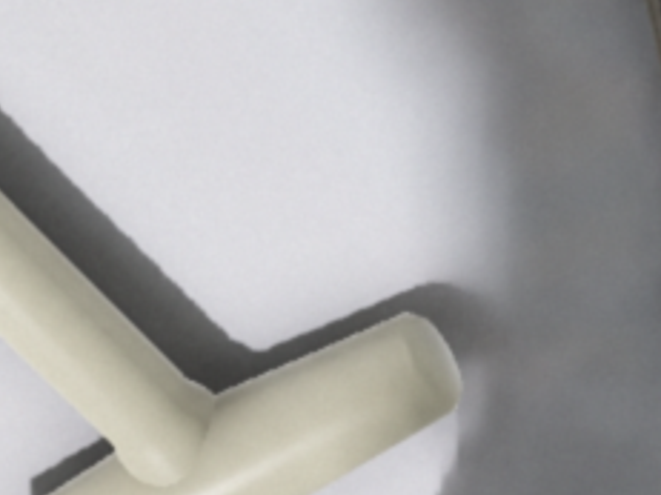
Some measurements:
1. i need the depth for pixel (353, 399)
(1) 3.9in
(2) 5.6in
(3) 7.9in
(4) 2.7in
1
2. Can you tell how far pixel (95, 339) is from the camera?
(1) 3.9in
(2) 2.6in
1
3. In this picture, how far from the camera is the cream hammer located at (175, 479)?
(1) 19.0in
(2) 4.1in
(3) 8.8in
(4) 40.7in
2
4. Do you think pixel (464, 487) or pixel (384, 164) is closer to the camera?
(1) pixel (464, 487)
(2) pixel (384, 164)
2
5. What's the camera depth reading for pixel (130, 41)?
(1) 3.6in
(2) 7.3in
1
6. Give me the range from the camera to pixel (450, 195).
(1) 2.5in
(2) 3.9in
2
